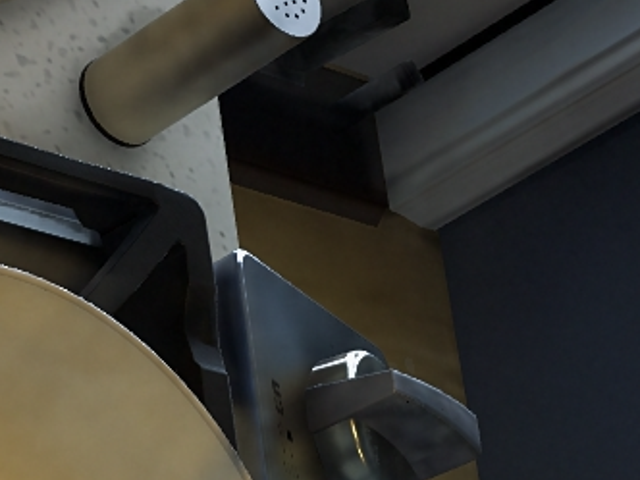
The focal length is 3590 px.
dist the range knob seen at 365,398 to the metal cylinder seen at 241,16 (mm)	121
the metal cylinder seen at 241,16 camera range (mm)	1068
lens-to-range knob seen at 365,398 distance (mm)	1083
depth to pixel 455,234 (mm)	2718
pixel 168,311 camera distance (mm)	1050
